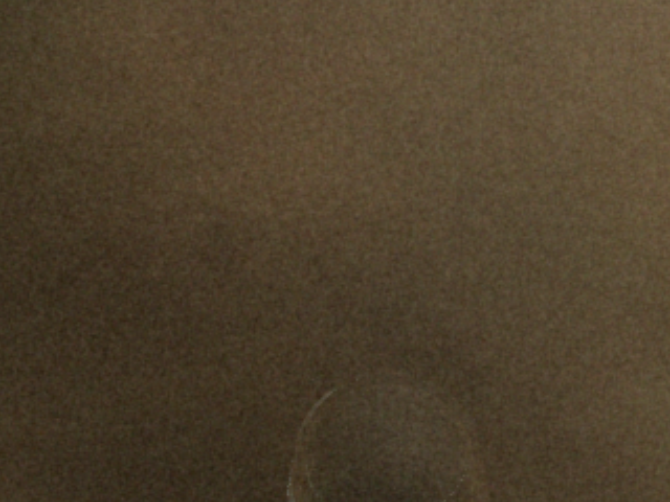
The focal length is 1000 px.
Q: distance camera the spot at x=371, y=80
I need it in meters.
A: It's 0.274 meters away.
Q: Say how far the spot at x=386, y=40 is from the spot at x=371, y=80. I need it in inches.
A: They're about 0.4 inches apart.
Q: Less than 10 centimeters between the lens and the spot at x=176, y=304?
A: no
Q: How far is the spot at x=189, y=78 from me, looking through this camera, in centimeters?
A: Close to 27.6 centimeters.
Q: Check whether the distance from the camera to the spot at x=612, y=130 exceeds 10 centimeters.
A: yes
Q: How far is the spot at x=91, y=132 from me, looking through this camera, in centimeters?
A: I'd estimate 28.1 centimeters.
